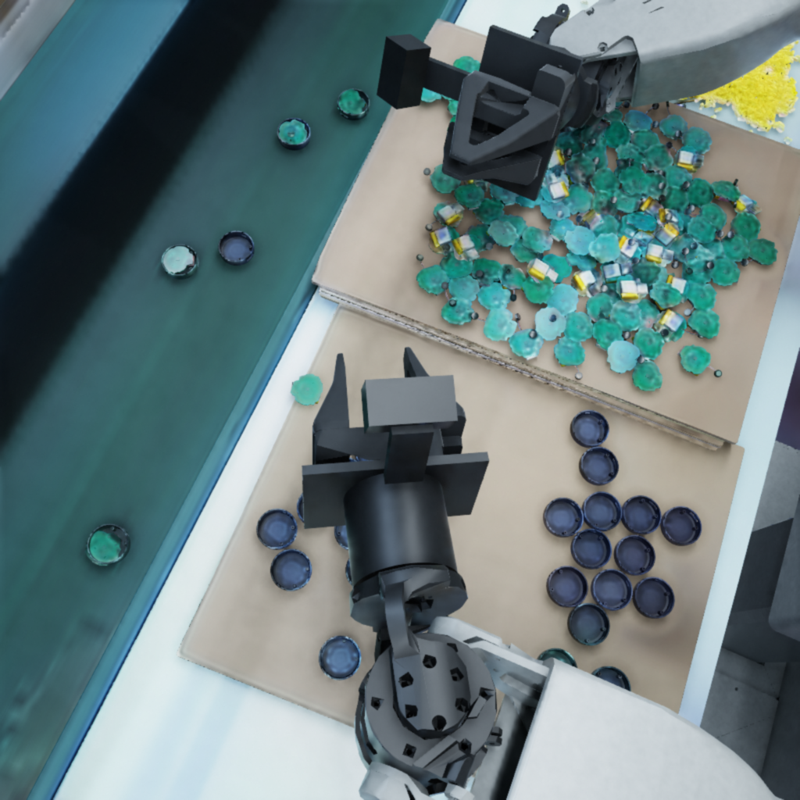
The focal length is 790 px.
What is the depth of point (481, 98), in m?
0.51
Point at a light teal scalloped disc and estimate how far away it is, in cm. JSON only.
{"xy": [628, 322], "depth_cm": 63.4}
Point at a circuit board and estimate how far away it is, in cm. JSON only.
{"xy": [305, 385], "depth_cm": 62.7}
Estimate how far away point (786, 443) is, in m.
1.41
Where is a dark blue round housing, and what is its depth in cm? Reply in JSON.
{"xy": [293, 566], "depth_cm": 58.4}
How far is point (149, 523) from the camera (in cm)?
60.2
